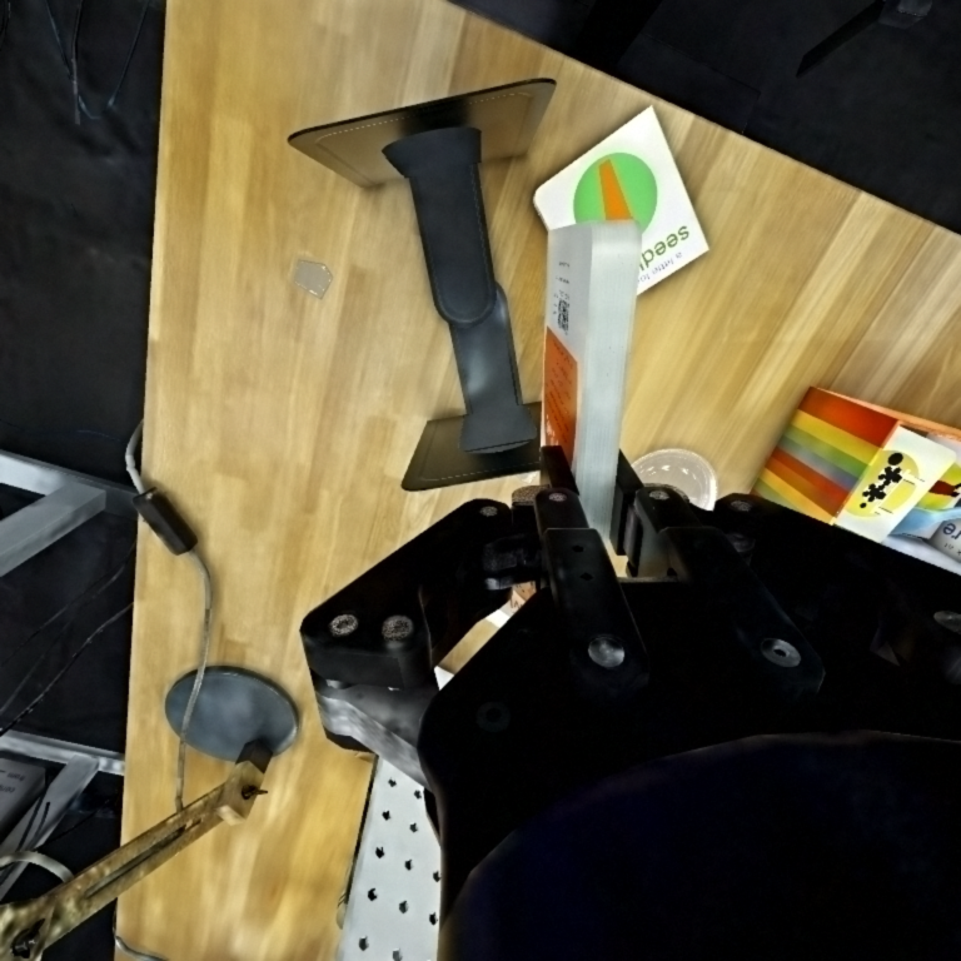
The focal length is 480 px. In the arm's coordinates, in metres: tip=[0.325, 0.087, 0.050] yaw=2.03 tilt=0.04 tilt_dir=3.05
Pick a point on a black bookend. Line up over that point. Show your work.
Black bookend: pixel (463, 259)
Going straight down, the gripper lands at: (553, 418)
Error right in the image ≈ -0.045 m
Error up in the image ≈ 0.069 m
Image right, in the arm's axes = (cos(yaw), sin(yaw)) = (cos(2.03), sin(2.03)) = (-0.443, 0.896)
Image up, in the arm's axes = (-sin(yaw), cos(yaw)) = (-0.896, -0.443)
Move = error right × image right + error up × image up = -0.045 × (-0.443, 0.896) + 0.069 × (-0.896, -0.443) = (-0.042, -0.071) m
Goal = tip + move = (0.325, 0.087) + (-0.042, -0.071) = (0.283, 0.016) m
Distance to move = √((-0.042)² + (-0.071)²) = 0.082 m
Already lined up (within 0.02 m)? 0.082 ≥ 0.02, so no
